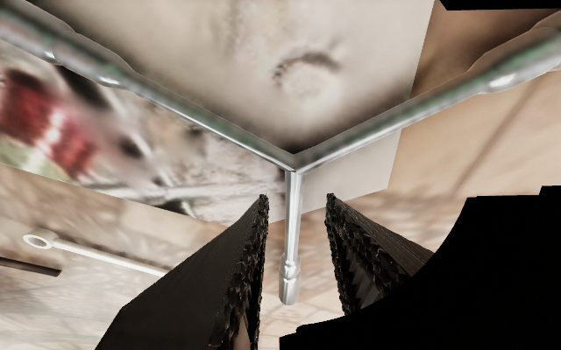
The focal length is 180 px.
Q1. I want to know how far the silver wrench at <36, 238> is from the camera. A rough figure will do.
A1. It's 16 cm away.

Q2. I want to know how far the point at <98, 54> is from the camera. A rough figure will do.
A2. It's 7 cm away.

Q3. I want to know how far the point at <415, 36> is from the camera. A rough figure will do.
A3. It's 8 cm away.

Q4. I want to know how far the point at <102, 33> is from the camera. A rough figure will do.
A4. It's 8 cm away.

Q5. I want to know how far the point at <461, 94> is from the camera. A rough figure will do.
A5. It's 8 cm away.

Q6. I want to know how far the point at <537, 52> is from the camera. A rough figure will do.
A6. It's 7 cm away.

